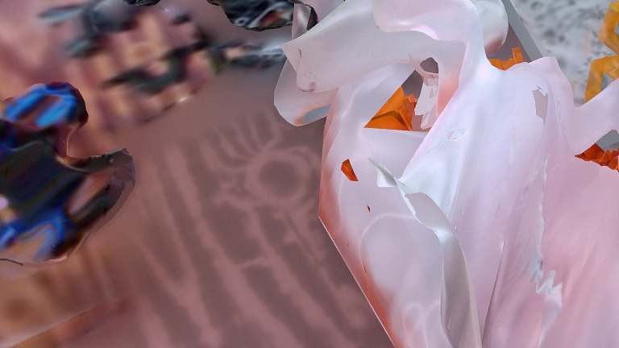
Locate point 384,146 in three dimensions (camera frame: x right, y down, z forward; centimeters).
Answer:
(4.4, -1.6, 91.8)

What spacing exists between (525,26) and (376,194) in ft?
0.629

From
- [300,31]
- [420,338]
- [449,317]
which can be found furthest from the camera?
[300,31]

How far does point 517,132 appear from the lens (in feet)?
2.907

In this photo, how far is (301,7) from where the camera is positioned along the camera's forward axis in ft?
3.295

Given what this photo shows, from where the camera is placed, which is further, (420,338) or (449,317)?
(420,338)

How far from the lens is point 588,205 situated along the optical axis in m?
0.886

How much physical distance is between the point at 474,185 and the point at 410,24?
98mm

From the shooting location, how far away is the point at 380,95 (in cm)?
93.7

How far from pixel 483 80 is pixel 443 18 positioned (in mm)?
42

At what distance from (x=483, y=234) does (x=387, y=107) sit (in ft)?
0.575

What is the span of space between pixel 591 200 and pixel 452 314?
111 mm

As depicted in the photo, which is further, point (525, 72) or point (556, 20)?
point (556, 20)

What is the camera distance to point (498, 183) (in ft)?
2.896

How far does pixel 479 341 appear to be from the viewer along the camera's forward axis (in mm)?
806

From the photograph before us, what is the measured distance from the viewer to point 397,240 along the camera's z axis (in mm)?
914

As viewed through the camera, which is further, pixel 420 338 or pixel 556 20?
pixel 556 20

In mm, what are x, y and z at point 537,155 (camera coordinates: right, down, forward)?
(128, -10, 880)

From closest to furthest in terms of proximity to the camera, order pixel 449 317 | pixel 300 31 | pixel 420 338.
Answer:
pixel 449 317
pixel 420 338
pixel 300 31

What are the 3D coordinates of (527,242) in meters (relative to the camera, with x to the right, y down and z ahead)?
(0.123, 0.039, 0.884)

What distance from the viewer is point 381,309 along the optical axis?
0.967 metres

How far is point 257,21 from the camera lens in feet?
3.536

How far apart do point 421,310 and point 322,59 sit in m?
0.161
